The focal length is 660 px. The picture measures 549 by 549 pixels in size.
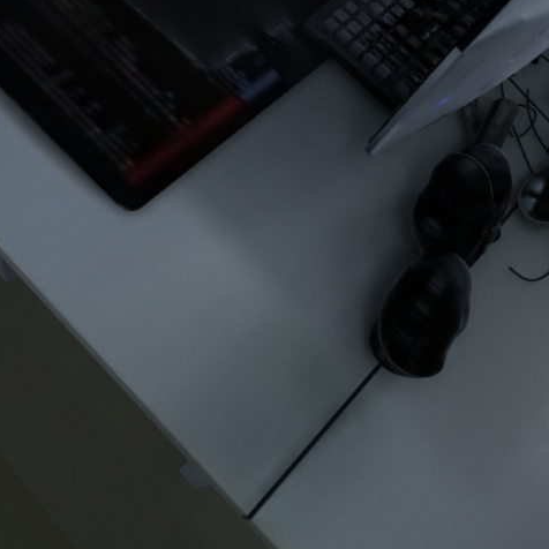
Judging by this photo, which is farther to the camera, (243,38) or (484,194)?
(243,38)

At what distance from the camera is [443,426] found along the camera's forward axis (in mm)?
608

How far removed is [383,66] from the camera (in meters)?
0.699

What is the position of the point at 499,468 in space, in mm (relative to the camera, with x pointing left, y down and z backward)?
(-200, 171, -610)

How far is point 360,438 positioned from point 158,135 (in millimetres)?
331

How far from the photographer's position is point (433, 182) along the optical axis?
1.996ft

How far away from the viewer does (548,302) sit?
68.5 centimetres

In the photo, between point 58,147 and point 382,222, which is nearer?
point 58,147

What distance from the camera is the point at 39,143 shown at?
588 millimetres

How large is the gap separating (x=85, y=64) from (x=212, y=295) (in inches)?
10.20

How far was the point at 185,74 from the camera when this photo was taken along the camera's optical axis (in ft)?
2.137

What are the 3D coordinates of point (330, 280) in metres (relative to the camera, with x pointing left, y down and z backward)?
(-0.052, 0.005, -0.624)

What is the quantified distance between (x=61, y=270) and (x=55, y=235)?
3.2cm

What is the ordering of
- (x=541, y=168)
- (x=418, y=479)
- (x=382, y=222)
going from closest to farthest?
(x=418, y=479) < (x=382, y=222) < (x=541, y=168)

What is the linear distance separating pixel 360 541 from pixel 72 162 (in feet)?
1.335

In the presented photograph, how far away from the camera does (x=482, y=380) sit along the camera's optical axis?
0.635 meters

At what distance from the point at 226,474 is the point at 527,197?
41.7cm

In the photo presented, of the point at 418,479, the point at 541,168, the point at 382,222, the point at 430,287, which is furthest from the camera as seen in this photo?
the point at 541,168

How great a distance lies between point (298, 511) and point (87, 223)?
11.78 inches

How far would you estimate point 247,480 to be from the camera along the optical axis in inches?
21.45

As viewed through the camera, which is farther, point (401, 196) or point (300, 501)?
point (401, 196)

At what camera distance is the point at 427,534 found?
572mm

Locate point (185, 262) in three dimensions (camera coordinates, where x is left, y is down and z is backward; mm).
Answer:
(80, -11, -590)
